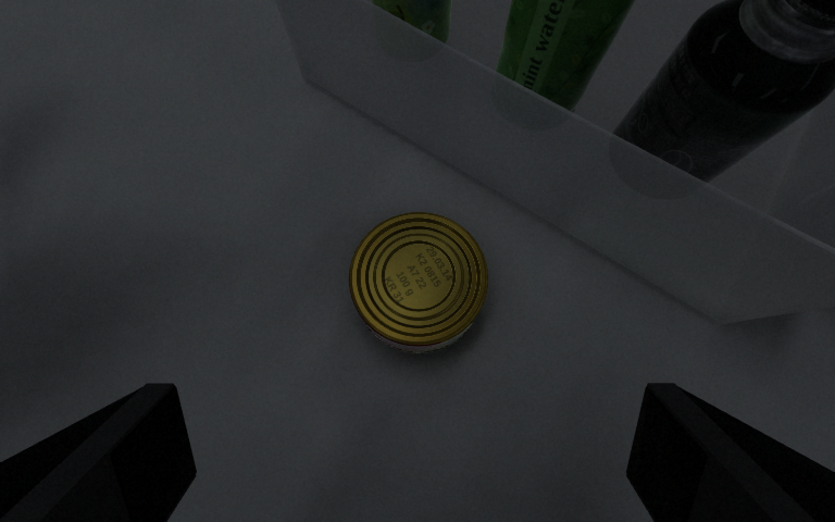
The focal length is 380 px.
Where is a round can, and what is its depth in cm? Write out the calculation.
Pixel: (404, 300)
Endpoints: (369, 231), (467, 329)
Size in pixels = sqrt((467 - 369)**2 + (329 - 231)**2) = 139 px
Real size ~ 7.4 cm
Distance from the camera = focal length * real size / size in pixels = 380 * 7.4 / 139 = 20.2 cm
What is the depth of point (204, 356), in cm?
22.0
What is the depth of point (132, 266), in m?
0.238
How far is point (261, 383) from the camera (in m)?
0.215
